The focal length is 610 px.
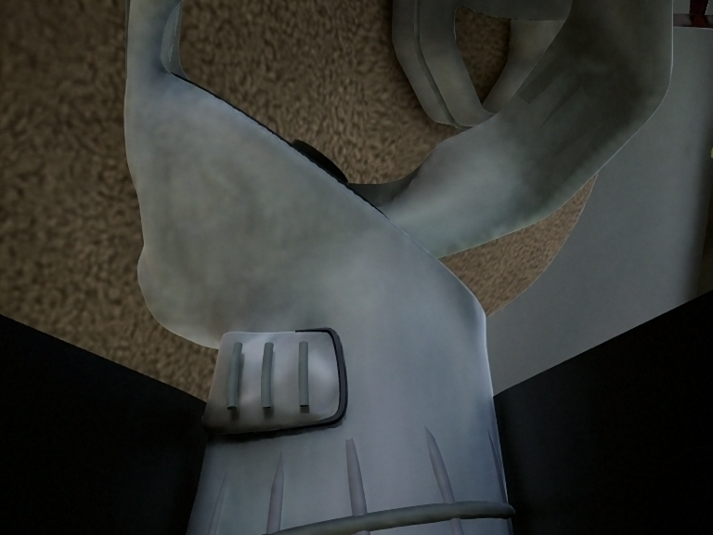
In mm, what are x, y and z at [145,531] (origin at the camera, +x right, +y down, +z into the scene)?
(-22, 28, 64)

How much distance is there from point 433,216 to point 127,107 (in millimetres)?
80

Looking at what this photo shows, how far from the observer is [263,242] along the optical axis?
0.085 meters

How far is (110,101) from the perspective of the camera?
0.150 meters

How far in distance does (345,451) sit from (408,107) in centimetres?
18.8

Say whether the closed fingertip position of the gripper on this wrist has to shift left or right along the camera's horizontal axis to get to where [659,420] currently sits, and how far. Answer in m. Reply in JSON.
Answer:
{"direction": "right", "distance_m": 0.023}

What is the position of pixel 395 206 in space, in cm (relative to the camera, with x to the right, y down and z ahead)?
(1.0, -1.5, 15.4)

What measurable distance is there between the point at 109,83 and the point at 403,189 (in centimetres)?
7.7

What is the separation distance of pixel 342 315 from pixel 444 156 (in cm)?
8.5

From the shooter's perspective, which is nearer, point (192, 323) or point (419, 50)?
point (192, 323)

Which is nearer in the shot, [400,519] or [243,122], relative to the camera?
[400,519]

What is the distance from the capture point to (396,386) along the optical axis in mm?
70

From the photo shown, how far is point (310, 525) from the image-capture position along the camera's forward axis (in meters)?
0.061

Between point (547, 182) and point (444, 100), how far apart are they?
9.8 cm

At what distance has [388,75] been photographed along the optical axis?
22.2cm

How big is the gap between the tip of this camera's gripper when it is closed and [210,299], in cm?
2.9

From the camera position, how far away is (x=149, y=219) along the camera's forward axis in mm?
101

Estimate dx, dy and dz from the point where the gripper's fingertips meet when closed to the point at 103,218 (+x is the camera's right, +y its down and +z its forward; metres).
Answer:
(-0.061, -0.038, 0.059)

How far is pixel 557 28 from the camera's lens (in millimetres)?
260

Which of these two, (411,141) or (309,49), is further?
(411,141)

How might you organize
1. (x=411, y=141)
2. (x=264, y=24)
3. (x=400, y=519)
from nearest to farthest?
1. (x=400, y=519)
2. (x=264, y=24)
3. (x=411, y=141)

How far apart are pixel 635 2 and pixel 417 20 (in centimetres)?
12.0

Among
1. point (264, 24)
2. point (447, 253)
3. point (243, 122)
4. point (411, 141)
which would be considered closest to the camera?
point (243, 122)

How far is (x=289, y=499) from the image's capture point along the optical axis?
0.064 metres

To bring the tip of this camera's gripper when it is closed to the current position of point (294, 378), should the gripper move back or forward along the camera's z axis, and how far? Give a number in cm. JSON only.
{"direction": "back", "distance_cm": 2.4}

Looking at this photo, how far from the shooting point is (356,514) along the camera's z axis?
61 millimetres

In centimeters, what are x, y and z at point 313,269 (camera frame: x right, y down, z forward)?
(-0.6, 0.0, 8.1)
